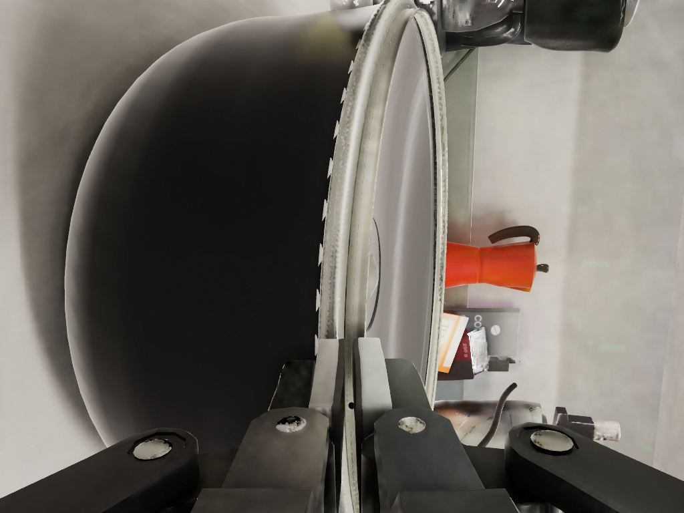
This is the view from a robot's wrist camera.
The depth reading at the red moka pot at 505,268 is 0.95 m.
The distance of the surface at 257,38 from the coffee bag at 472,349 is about 0.98 m.
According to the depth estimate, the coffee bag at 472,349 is 1.07 m from the camera.
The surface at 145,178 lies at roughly 0.15 m from the camera.
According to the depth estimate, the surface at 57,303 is 0.18 m from the camera.
